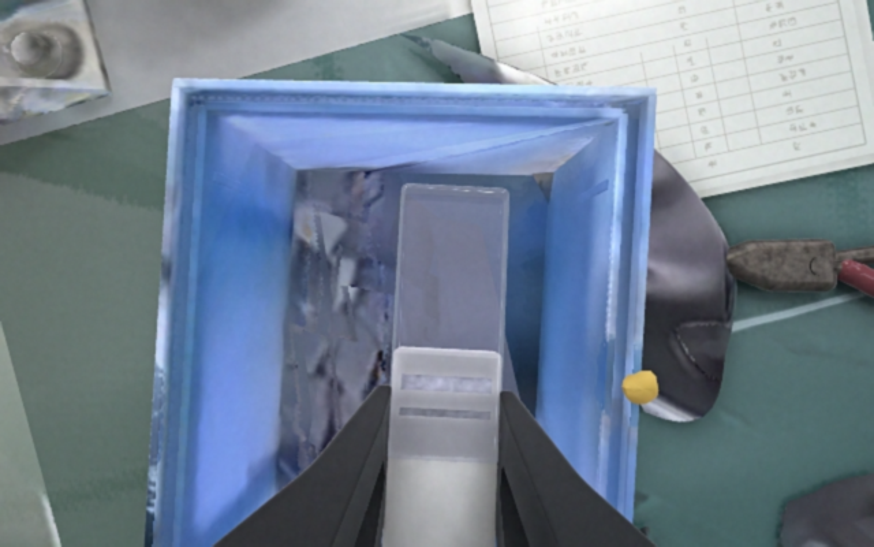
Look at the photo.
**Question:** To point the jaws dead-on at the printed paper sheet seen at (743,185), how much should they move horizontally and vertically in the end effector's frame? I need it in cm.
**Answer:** Move 11.0 cm right and 1.2 cm up.

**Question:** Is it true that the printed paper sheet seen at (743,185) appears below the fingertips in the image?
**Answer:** No.

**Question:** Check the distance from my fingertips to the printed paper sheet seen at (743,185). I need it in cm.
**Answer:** 15.4 cm in a straight line.

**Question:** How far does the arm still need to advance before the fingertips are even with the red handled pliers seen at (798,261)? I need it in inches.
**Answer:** 3.4 in.

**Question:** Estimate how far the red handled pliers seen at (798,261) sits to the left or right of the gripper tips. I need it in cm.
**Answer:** Roughly 12.6 cm right.

